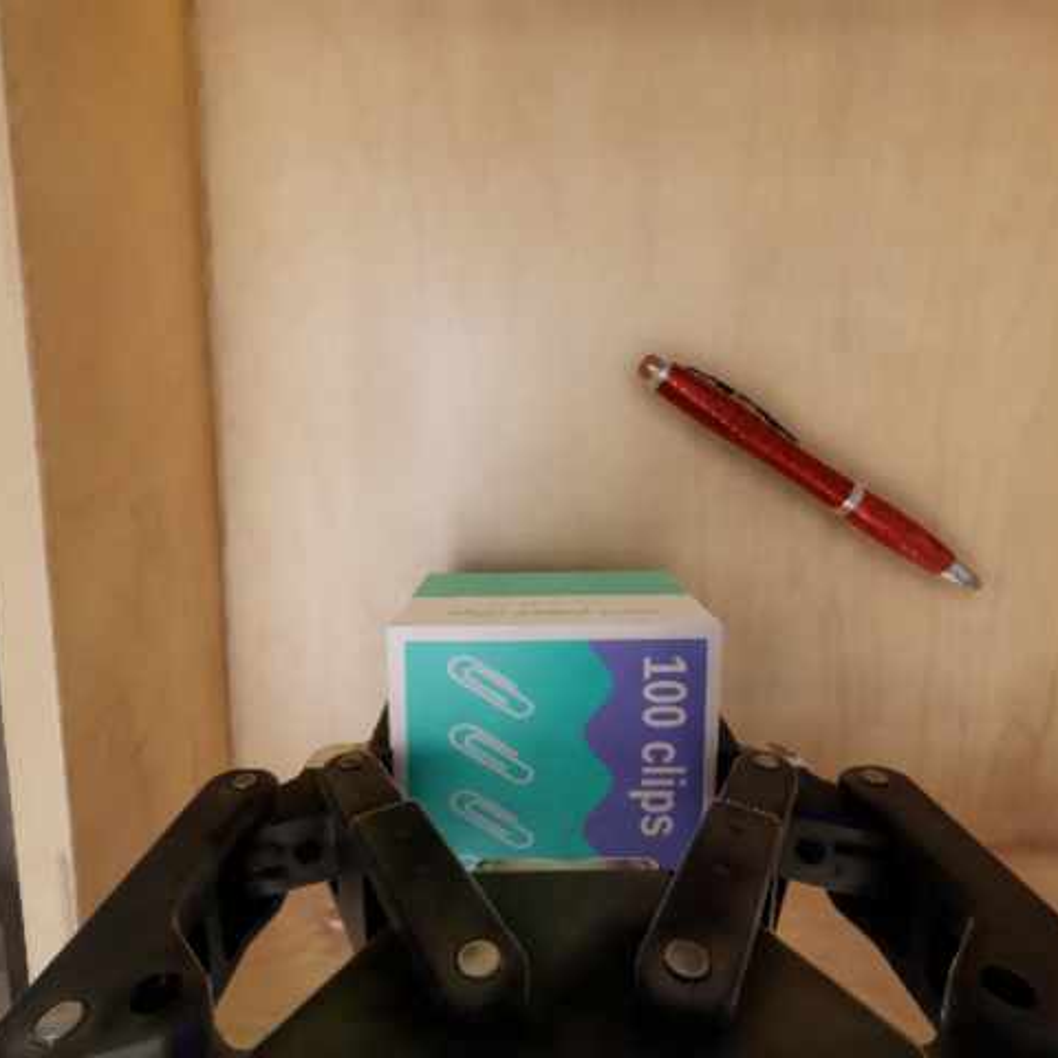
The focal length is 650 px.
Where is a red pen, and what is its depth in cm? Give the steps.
Pixel: (878, 523)
Edge pixels: (643, 358), (982, 584)
Span in the image = √((982 − 643)² + (584 − 358)²) = 407 px
Real span ≈ 13.4 cm
Depth = focal length × real span ÷ span in the image = 650 × 13.4 ÷ 407 = 21.4 cm
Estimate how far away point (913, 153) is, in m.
0.207
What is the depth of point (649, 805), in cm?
14.1
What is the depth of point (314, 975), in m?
0.179
